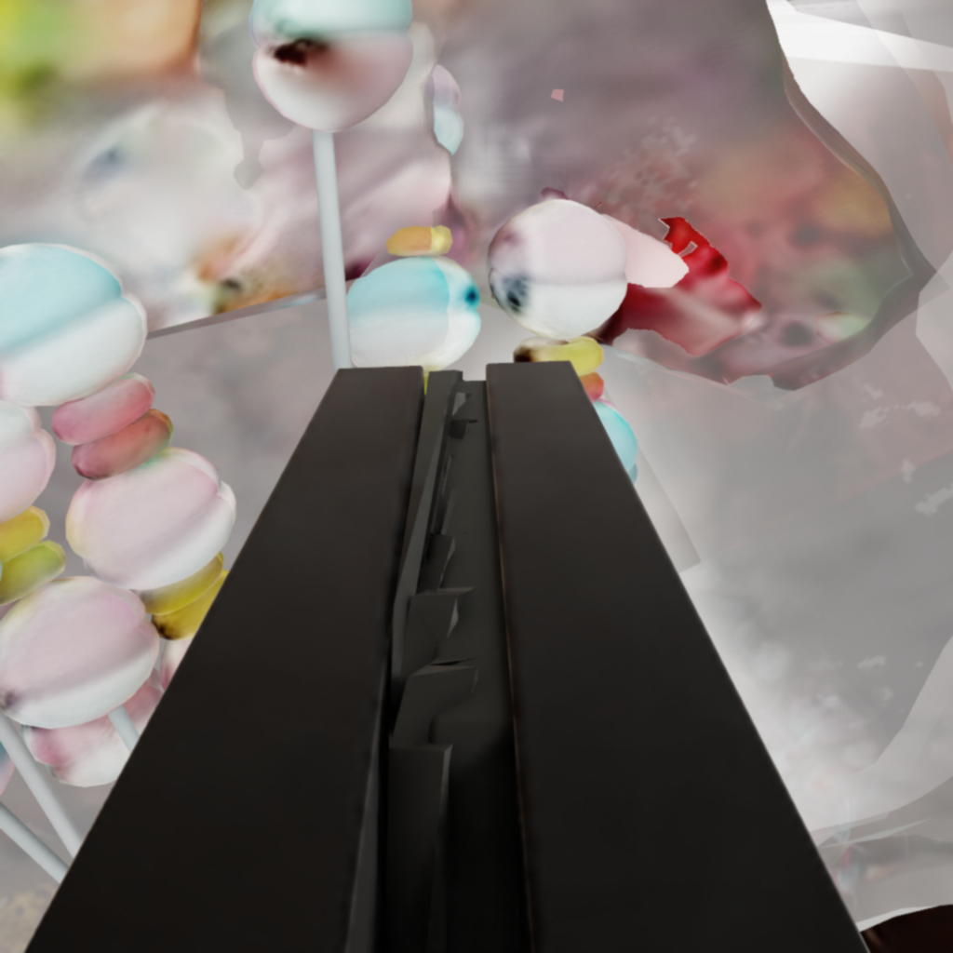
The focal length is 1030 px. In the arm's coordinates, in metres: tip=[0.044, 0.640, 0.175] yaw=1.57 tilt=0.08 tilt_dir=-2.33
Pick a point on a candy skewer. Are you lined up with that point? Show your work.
Candy skewer: at (355, 42)
Spot straight below the gripper: (502, 303)
Gap right in the picture: about -0.021 m
Gap up in the picture: about 0.046 m
Picture right, in the arm's axes = (cos(yaw), sin(yaw)) = (cos(1.57), sin(1.57)) = (0.001, 1.000)
Picture up, in the arm's axes = (-sin(yaw), cos(yaw)) = (-1.000, 0.001)
Move = gap right * picture right + gap up * picture up = -0.021 * (0.001, 1.000) + 0.046 * (-1.000, 0.001) = (-0.046, -0.021) m
Goal = tip + move = (0.044, 0.640) + (-0.046, -0.021) = (-0.002, 0.619) m
Length of the move = sqrt((-0.046)^2 + (-0.021)^2) = 0.051 m
Lined up (within 0.02 m)? 0.051 >= 0.02, so no
